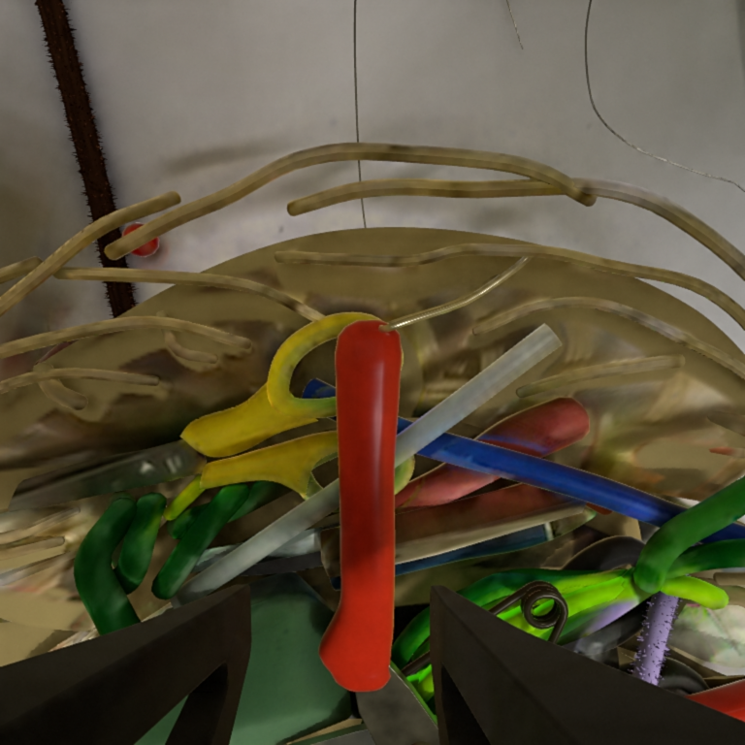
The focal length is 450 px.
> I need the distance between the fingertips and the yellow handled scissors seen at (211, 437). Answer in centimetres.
6.1 cm
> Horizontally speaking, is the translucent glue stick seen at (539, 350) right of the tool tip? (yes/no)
Yes
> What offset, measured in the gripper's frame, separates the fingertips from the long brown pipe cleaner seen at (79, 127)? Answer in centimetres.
Left 9.0 cm, up 12.3 cm, forward 7.1 cm
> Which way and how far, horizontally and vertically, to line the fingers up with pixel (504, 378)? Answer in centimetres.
Right 4.0 cm, up 4.4 cm
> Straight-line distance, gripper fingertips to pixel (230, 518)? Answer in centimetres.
6.7 cm
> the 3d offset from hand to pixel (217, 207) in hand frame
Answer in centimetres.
Left 2.5 cm, up 8.1 cm, forward 0.8 cm
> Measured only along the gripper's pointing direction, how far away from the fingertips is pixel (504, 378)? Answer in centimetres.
3.0 cm
